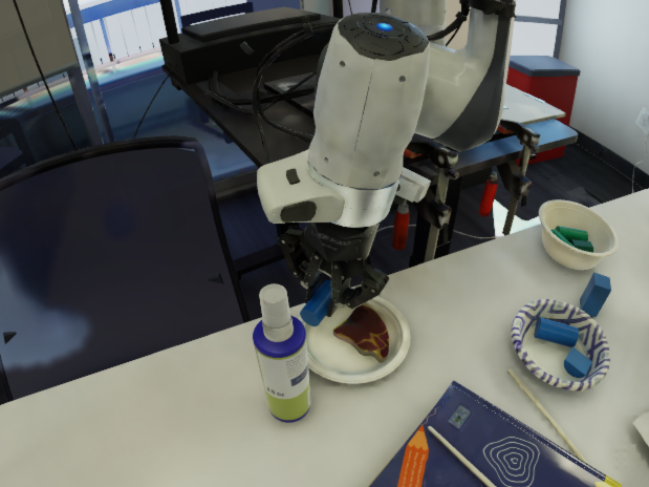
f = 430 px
How much farther than the surface at (482, 75) is the white bowl located at (578, 217) from the camera? -> 35.5 cm.
Say whether the patterned bowl located at (598, 350) is located less than 20 cm from the camera that shot this. True or false? -> False.
Could you tell me how far apart the patterned bowl located at (598, 350) and the white bowl located at (578, 217) really are? -> 30.2 cm.
